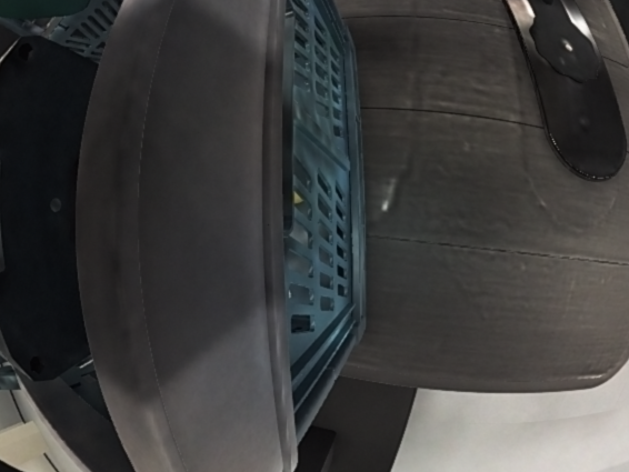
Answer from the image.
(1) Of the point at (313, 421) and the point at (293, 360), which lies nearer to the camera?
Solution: point at (293, 360)
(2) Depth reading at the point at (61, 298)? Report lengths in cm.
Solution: 4.7
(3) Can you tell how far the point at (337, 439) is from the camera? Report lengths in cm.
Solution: 74.6
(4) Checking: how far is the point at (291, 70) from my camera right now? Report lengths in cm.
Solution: 6.8
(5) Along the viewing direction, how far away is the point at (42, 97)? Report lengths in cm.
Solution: 3.6
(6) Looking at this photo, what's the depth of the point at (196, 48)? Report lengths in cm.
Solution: 2.7
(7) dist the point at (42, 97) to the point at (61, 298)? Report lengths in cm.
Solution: 4.8
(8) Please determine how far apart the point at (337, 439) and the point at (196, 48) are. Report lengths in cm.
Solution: 100.2
